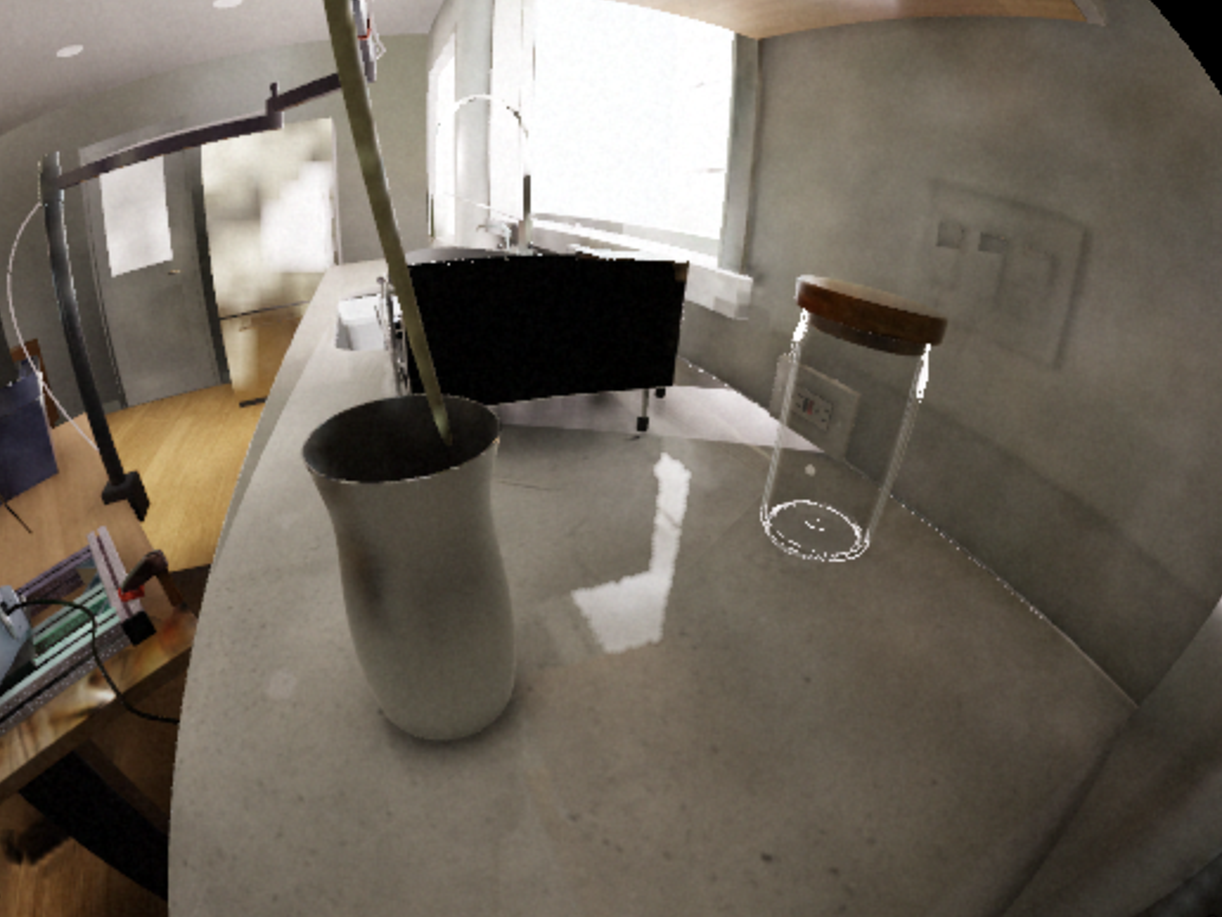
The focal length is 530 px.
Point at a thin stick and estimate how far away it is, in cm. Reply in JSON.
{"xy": [335, 1], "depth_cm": 7.6}
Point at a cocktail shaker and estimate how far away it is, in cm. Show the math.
Location: (453, 683)
Opposite edges: (341, 572), (503, 561)
Apparent span = √((503 - 341)² + (572 - 561)²) = 162 px
Physical span ≈ 7.2 cm
Distance from the camera = focal length · physical span / apparent span = 530 · 7.2 / 162 = 23.6 cm
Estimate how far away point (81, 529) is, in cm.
64.7
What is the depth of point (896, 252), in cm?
41.2
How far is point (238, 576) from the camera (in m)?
0.357
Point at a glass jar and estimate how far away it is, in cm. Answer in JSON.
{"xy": [815, 458], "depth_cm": 35.9}
